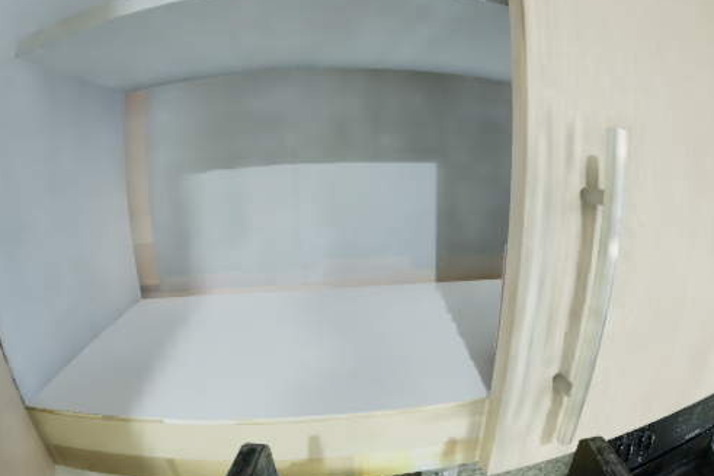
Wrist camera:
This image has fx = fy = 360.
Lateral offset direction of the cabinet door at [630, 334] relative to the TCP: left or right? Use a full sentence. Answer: With respect to the fingers, the cabinet door at [630, 334] is located on the right.
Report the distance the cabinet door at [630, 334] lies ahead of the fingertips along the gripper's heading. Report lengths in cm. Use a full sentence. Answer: Along the tool axis, the cabinet door at [630, 334] sits beyond the tool tip by 14.0cm.
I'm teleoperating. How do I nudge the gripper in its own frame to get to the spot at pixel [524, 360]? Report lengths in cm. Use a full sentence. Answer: In the end effector's own frame, reaching the spot at pixel [524, 360] takes a move of 7.7cm to the right, 3.8cm down and 12.2cm forward.
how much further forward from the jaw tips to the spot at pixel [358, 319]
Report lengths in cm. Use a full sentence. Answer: The fingertips would draw level with the spot at pixel [358, 319] after a forward move of 28.5cm.
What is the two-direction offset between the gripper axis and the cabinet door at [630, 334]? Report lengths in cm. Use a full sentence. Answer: The sideways and vertical offset from the gripper's axis to the cabinet door at [630, 334] is 17.7cm to the right and 3.2cm down.
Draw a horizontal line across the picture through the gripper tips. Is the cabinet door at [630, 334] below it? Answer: No.
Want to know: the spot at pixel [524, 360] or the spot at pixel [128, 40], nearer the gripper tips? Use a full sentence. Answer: From the fingertips, the nearer of the spot at pixel [524, 360] and the spot at pixel [128, 40] is the spot at pixel [524, 360].
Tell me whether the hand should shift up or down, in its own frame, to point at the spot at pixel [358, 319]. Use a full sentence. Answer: In gripper coordinates, the vertical direction toward the spot at pixel [358, 319] is down.
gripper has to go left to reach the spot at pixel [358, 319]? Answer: yes
